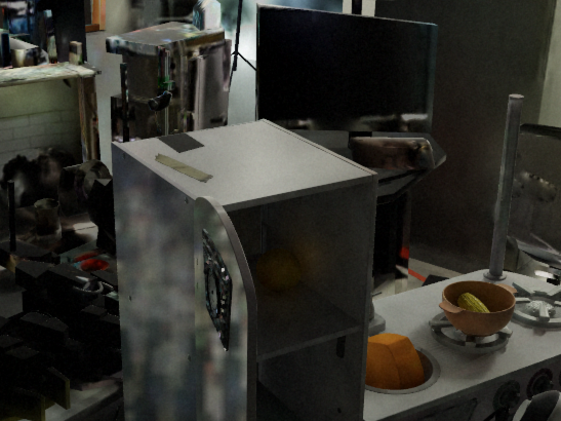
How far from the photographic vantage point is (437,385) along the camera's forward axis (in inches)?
56.25

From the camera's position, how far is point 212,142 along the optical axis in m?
1.306

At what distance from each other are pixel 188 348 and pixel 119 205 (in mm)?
249

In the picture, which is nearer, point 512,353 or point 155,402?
point 155,402

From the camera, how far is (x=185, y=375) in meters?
1.215

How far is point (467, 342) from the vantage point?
1509 millimetres

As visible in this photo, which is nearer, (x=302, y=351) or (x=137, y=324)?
(x=137, y=324)

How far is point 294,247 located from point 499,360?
1.302 ft

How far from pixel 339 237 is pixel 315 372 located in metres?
0.248

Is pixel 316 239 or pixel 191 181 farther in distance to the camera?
pixel 316 239

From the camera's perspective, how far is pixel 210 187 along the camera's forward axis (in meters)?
1.137

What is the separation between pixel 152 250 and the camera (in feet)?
4.044

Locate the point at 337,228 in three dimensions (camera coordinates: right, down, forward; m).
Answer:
(0.081, 0.025, 1.287)

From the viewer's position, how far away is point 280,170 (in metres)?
1.200

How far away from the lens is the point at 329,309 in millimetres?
1317

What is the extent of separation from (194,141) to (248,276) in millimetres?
488

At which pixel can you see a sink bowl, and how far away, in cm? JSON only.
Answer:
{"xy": [427, 366], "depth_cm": 150.2}

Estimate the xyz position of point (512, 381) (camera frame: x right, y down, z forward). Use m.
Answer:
(0.373, 0.275, 1.489)

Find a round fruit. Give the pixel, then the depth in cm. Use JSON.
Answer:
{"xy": [281, 267], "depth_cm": 133.1}
